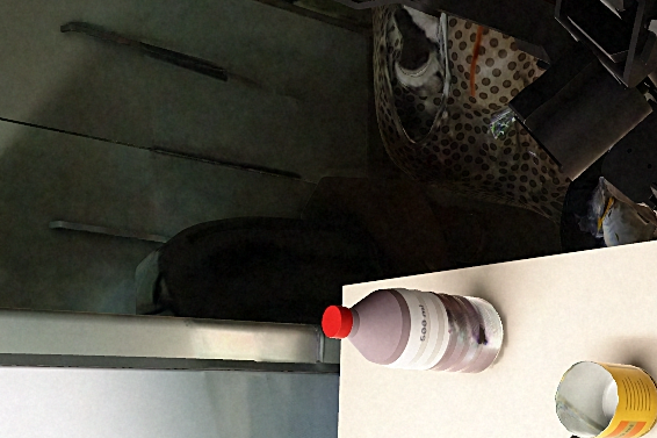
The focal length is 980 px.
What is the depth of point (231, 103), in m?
2.116
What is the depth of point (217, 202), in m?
2.078
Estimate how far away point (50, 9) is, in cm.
188.9
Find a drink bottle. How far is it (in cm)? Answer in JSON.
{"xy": [445, 346], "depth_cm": 92.9}
